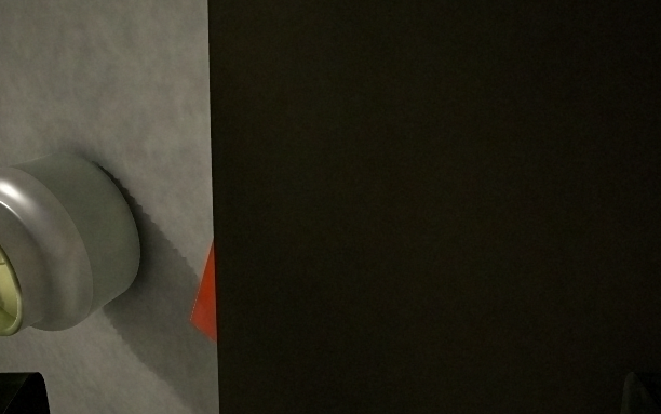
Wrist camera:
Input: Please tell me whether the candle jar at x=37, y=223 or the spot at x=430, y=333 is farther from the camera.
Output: The candle jar at x=37, y=223 is further away.
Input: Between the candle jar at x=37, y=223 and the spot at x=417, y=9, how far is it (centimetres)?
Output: Straight line: 23.4 centimetres.
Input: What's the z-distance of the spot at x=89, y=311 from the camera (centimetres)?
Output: Somewhere near 35.8 centimetres.
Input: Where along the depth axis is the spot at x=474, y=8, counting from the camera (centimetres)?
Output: Maybe 14.6 centimetres.
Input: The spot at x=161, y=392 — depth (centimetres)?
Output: 41.0 centimetres.
